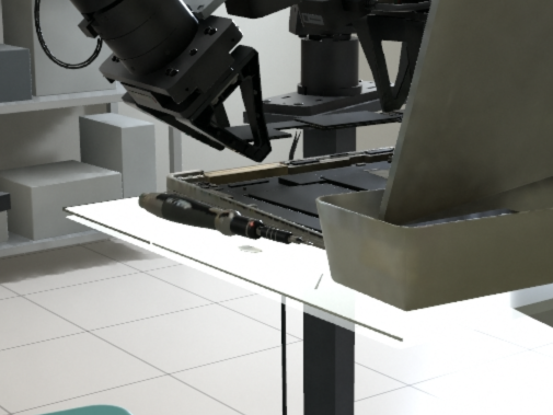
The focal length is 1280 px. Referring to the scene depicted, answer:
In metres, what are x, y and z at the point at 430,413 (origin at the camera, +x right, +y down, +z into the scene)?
(0.335, 0.447, 2.789)

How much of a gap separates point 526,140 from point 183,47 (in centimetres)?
23.4

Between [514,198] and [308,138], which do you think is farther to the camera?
[308,138]

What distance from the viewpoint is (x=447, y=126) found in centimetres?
68.7

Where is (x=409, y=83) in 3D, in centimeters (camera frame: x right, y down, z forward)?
(10.5, -9.8, 101.4)

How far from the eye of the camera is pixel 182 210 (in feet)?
2.71

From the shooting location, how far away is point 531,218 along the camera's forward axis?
67.4 cm

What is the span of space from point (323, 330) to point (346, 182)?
52.5 centimetres

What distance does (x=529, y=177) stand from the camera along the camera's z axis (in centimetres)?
76.5

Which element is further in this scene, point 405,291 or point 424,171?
point 424,171

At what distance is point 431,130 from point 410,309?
9.8cm

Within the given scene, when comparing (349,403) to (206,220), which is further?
(349,403)

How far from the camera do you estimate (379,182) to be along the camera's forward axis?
3.004 ft

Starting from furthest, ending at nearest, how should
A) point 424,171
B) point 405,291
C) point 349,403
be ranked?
point 349,403 > point 424,171 > point 405,291

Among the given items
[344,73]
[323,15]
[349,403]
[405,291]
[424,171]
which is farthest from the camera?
[349,403]

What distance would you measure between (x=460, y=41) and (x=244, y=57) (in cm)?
22.2

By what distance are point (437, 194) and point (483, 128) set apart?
45mm

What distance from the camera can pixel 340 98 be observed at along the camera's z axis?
4.390 ft

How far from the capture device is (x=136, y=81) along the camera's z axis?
2.765ft

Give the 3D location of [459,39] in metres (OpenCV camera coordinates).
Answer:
(0.092, -0.085, 0.649)

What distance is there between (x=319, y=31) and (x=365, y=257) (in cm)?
70.3

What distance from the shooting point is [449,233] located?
64.9cm

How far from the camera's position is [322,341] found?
1422 mm
